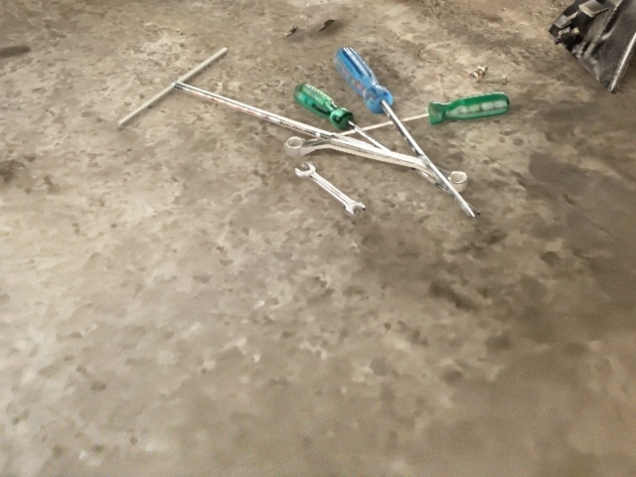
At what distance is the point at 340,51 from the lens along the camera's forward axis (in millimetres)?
1365

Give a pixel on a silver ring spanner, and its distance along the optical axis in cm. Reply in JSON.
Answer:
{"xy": [404, 159], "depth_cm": 119.7}

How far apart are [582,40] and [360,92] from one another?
0.959 feet

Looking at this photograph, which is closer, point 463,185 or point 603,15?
point 463,185

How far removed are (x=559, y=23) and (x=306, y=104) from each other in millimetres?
337

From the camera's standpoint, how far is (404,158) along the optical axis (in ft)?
3.932

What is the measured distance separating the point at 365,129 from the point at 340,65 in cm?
12.3

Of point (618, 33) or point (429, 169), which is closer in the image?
point (429, 169)

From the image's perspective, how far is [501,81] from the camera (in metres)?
1.335

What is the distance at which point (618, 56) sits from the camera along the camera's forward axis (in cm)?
130.4

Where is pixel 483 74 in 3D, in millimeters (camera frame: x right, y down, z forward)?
(205, -203, 1346)

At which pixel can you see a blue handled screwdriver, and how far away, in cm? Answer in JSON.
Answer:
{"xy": [346, 63], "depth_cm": 134.6}

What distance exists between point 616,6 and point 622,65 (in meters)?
0.080

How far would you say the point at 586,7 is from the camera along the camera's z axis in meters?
1.239

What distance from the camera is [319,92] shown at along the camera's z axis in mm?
1311

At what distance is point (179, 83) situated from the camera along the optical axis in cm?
137.1

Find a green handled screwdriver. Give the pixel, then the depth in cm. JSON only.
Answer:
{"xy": [308, 100], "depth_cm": 130.5}

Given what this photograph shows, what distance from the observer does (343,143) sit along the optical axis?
1.226 metres

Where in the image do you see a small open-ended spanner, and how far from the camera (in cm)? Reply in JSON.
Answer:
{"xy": [326, 186], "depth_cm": 119.8}

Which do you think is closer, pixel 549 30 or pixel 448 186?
pixel 448 186

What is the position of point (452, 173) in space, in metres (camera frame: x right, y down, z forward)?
(0.147, -0.071, 1.189)
